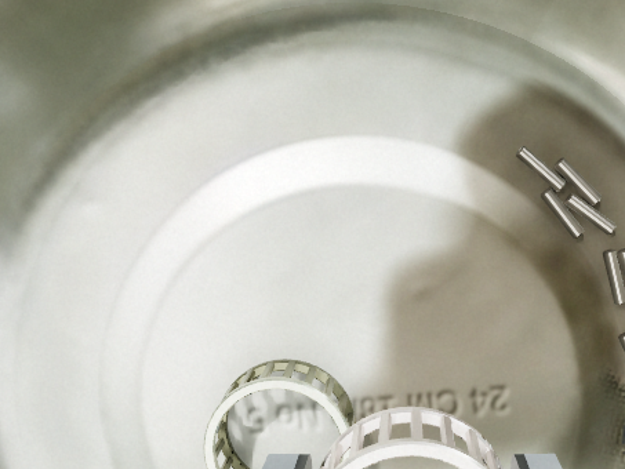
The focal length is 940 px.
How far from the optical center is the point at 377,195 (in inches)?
8.55

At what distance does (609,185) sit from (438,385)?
0.06m

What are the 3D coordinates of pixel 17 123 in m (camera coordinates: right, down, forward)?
(-0.063, -0.023, 0.212)

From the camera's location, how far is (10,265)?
0.23 metres

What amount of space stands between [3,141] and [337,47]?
0.08 m

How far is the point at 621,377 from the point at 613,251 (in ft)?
0.10

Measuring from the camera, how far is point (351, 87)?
0.22 meters

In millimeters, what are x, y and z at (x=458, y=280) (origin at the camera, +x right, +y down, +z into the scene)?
(34, 11, 218)

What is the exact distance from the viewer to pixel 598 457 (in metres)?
0.22

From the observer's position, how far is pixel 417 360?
0.22 metres

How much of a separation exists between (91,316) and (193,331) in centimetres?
2.6

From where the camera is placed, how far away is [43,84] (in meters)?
0.21

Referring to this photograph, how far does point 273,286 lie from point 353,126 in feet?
0.14

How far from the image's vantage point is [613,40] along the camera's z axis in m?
0.20

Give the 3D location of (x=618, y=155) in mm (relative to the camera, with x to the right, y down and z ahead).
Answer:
(71, -18, 215)

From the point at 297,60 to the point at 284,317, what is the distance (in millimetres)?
59

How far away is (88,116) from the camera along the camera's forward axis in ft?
0.73

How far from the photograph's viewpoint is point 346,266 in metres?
0.22
